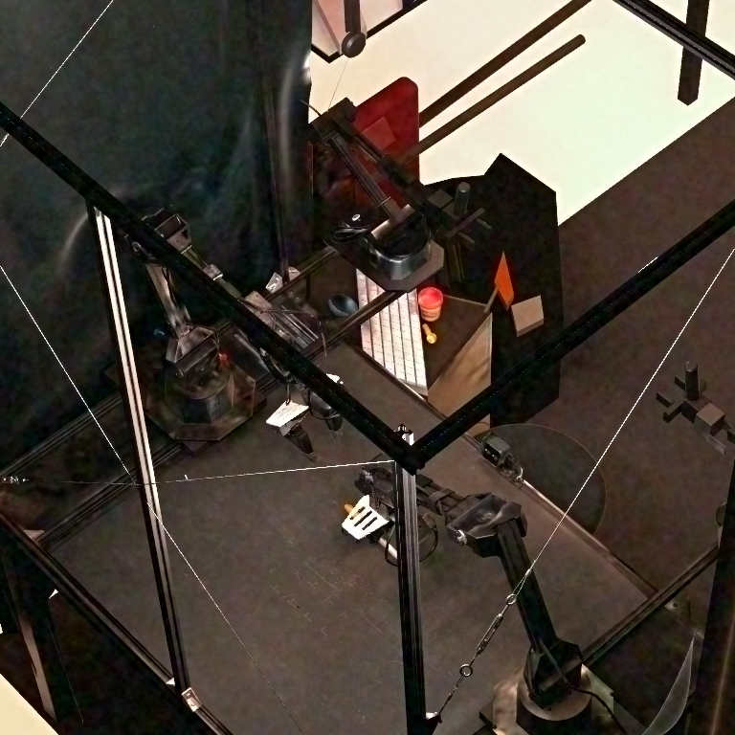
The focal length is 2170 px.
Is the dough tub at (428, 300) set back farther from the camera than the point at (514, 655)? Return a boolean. True
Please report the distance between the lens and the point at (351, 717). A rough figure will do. Roughly 12 feet
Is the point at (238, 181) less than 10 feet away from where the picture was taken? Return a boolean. False
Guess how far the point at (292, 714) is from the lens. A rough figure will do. Roughly 12 feet
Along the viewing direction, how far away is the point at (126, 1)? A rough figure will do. Roughly 12 feet
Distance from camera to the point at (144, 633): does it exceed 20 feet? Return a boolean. False
